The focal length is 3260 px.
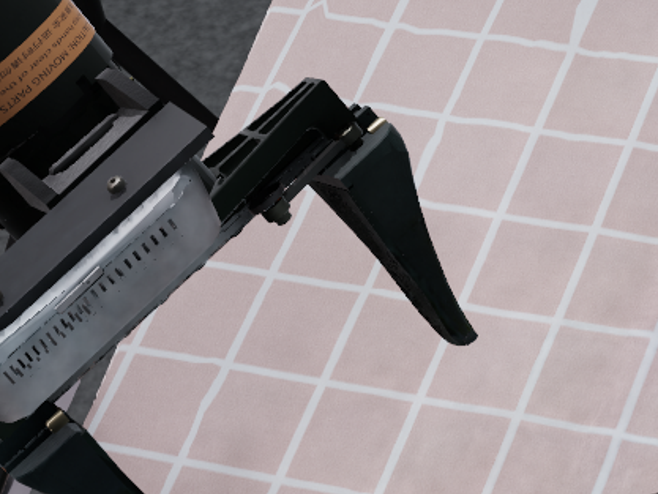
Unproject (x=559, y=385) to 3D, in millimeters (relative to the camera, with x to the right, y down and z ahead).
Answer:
(85, 51, 1206)

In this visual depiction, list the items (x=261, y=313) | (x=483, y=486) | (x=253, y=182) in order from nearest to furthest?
1. (x=253, y=182)
2. (x=483, y=486)
3. (x=261, y=313)

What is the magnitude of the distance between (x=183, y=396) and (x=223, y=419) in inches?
0.79

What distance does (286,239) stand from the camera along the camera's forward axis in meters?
1.281

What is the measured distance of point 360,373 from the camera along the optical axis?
4.025 ft

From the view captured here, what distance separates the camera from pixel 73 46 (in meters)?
0.945

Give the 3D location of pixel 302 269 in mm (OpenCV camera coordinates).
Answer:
(-10, 9, 1269)

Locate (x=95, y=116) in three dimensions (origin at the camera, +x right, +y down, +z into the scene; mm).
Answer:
(-68, -38, 947)

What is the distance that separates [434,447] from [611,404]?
6.7 centimetres

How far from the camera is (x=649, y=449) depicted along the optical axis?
46.43 inches

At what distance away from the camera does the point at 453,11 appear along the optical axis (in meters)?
1.354

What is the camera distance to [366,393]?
1.219 metres

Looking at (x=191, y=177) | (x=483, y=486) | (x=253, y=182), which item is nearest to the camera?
(x=191, y=177)

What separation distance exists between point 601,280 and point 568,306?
1.8 centimetres

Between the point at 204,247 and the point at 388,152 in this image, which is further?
the point at 388,152

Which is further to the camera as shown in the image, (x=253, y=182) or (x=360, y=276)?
(x=360, y=276)

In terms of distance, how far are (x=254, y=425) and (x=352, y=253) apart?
3.55 inches

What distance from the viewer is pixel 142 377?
1244 millimetres

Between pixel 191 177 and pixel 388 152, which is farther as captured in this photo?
pixel 388 152

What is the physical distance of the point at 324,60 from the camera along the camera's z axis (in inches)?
53.01

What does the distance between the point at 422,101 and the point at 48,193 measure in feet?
1.415

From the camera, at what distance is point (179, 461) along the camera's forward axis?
1212 mm

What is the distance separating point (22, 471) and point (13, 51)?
123 mm
